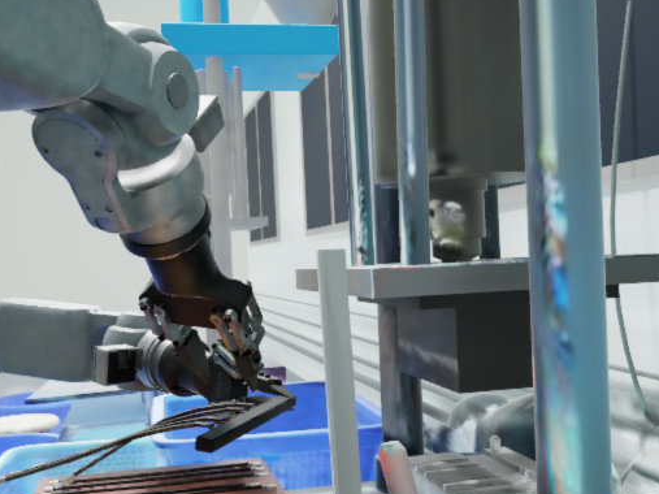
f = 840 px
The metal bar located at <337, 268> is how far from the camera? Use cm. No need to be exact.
52

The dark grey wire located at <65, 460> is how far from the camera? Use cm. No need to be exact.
75

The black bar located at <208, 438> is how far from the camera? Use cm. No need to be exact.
65

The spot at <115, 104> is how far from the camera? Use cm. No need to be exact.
49

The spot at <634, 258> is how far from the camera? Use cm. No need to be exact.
61

